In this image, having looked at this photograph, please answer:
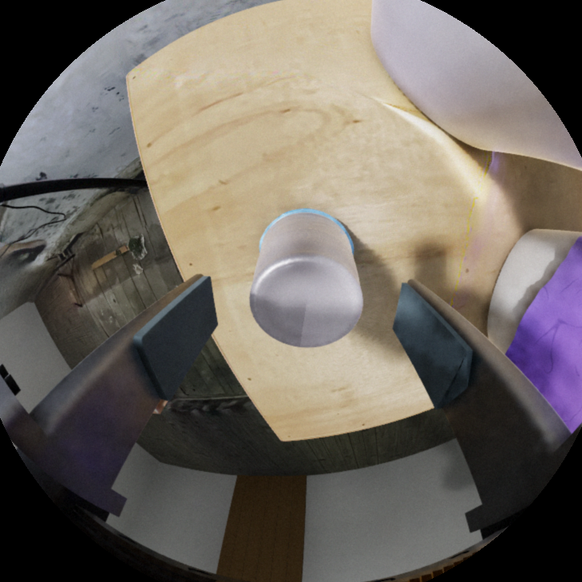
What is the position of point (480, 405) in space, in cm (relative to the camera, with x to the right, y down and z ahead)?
(4.0, 2.5, 3.0)

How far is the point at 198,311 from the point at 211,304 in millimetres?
12

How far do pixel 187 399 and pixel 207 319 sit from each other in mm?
1737

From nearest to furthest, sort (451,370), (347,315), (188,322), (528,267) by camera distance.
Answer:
1. (451,370)
2. (188,322)
3. (347,315)
4. (528,267)

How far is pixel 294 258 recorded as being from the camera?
0.077 metres

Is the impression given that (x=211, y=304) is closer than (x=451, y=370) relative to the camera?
No

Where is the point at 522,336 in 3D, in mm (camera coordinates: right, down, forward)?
(201, 39, 111)

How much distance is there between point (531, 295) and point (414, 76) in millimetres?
214

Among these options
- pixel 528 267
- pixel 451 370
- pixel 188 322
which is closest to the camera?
pixel 451 370

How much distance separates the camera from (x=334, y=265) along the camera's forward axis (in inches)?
3.04

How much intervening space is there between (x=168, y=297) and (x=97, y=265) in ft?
5.083

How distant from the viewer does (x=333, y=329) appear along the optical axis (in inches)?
3.51

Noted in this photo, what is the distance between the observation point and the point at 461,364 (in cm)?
3.7

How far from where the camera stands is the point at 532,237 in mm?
133

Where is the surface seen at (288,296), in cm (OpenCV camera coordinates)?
(-0.1, 0.2, 8.5)

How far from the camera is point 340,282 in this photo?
81mm

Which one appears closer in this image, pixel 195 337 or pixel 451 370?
pixel 451 370

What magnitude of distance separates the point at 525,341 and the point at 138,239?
1.319 metres

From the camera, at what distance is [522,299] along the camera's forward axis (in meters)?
0.129

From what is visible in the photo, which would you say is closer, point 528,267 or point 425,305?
point 425,305

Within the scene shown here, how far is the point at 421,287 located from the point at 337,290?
0.032 meters

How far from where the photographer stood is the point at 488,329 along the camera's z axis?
0.636 feet

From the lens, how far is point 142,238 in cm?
93.6
